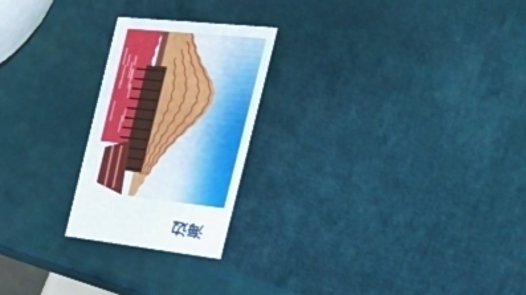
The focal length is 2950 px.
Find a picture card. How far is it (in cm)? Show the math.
Location: (198, 131)
Opposite edges: (143, 247), (197, 22)
Span in pixels = √((197 - 143)² + (247 - 22)²) = 231 px
Physical span ≈ 14.2 cm
Depth = focal length · physical span / span in pixels = 2950 · 14.2 / 231 = 181.3 cm
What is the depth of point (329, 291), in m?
1.669
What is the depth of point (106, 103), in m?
1.732
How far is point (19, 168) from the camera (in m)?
1.734
